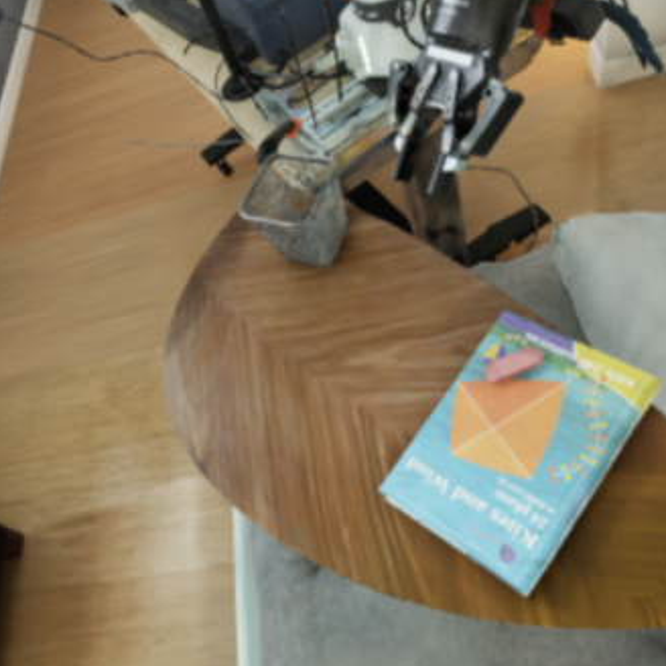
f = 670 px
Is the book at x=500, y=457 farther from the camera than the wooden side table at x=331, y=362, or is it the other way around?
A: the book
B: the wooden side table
B
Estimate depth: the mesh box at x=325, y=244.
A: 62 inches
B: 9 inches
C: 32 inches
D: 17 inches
C
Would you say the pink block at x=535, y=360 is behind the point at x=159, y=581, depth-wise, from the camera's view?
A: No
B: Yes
A
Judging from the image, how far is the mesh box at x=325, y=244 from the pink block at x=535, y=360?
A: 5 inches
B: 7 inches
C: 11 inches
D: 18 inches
C
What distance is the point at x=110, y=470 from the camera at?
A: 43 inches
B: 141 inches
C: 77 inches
C
